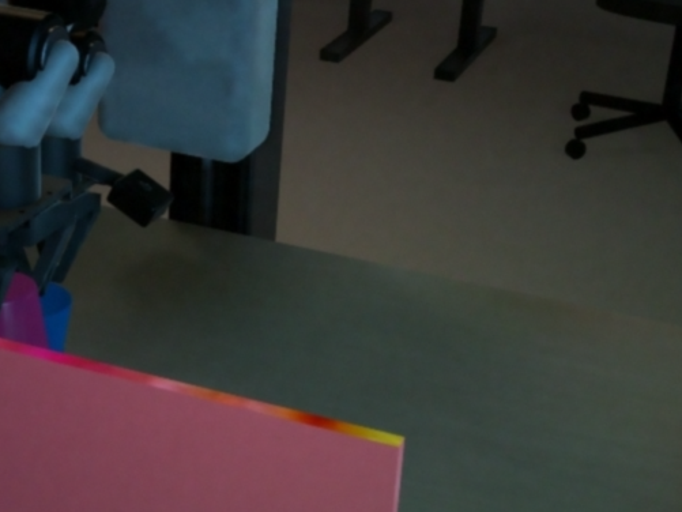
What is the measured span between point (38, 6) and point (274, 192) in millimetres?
713

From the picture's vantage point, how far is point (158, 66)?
1.433m

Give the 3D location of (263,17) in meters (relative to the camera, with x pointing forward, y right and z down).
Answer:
(1.418, -0.076, -0.235)

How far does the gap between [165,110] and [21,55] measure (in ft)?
1.619

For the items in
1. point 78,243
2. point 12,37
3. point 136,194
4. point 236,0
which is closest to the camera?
point 12,37

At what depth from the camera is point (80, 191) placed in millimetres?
1211

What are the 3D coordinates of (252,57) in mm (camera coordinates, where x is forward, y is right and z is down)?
(1415, -87, -195)

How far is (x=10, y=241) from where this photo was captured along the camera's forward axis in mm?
992

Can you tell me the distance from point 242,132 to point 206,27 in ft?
0.366

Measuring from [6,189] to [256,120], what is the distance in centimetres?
51.7

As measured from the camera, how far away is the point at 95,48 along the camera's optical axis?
46.98 inches

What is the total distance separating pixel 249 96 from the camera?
1430mm

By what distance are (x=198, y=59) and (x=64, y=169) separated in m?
0.270

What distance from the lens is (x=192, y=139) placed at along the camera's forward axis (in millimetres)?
1451

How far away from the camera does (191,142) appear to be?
1.453 meters

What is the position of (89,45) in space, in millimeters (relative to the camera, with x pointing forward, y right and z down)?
(1189, -209, -175)

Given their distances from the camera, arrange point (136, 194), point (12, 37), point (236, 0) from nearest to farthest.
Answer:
point (12, 37) → point (136, 194) → point (236, 0)

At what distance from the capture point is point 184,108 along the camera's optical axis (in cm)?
144.1

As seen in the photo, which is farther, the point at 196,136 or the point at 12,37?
the point at 196,136

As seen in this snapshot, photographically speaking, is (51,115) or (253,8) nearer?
(51,115)

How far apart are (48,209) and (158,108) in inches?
18.02

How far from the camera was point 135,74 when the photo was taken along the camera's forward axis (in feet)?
4.737

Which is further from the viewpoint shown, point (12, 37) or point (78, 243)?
point (78, 243)
